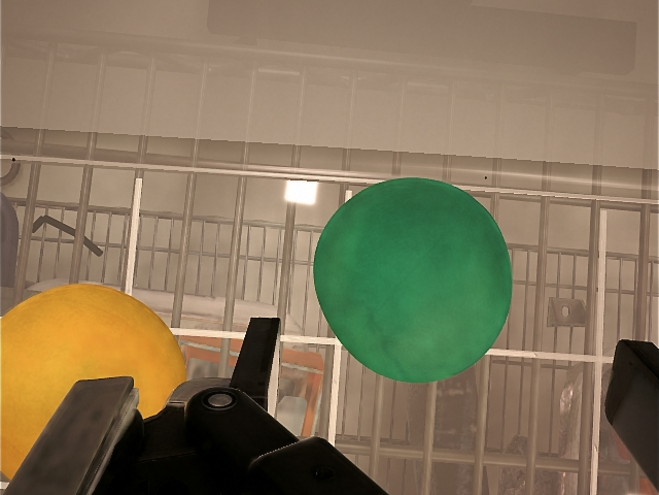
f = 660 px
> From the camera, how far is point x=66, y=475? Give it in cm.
8.7 cm
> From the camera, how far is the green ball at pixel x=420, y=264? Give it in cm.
19.4 cm
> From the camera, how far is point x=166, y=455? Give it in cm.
10.9 cm
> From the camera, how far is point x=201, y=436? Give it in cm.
10.8 cm
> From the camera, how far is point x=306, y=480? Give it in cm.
8.9 cm
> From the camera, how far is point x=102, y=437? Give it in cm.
9.6 cm
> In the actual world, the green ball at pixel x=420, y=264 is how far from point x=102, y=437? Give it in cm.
11.8 cm
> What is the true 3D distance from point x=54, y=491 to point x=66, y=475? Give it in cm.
0.3 cm
